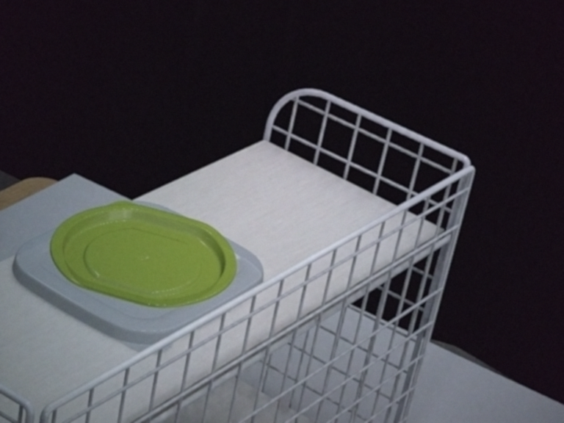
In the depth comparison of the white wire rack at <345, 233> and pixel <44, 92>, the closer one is the white wire rack at <345, 233>.
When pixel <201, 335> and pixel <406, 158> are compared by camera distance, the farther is pixel <406, 158>.
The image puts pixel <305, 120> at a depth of 209 cm.
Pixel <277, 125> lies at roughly 213 cm from the camera.
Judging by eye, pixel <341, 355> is 96 cm from the camera.
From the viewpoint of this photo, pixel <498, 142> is 196 cm away.
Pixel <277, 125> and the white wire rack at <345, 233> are 113 cm apart.
